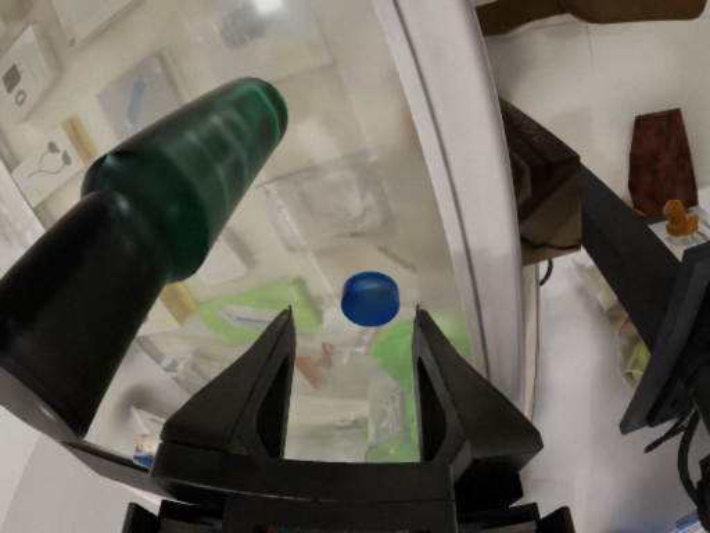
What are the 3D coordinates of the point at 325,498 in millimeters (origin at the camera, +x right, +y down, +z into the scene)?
(-6, 46, 62)

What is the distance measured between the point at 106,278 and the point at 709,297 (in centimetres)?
26.7

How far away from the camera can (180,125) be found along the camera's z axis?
61 millimetres

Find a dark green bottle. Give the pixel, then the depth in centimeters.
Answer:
(182, 195), 5.3 centimeters

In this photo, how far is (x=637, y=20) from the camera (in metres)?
0.305

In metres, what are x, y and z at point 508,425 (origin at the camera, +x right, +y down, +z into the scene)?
(0.037, 0.038, 0.077)

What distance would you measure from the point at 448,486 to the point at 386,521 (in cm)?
1.5

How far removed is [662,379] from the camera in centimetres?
20.4

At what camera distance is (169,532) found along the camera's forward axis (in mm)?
58

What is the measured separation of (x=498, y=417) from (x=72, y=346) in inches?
3.43

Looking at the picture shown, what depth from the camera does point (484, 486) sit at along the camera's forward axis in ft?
0.281

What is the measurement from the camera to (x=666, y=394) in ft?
0.677

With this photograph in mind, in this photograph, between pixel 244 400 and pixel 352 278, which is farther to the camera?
pixel 352 278

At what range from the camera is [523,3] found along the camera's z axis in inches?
15.84

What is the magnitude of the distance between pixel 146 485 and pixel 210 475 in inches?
19.18

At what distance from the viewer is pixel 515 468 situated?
0.077 m

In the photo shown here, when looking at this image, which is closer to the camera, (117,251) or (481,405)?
(117,251)

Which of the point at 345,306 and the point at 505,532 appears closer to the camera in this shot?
the point at 505,532
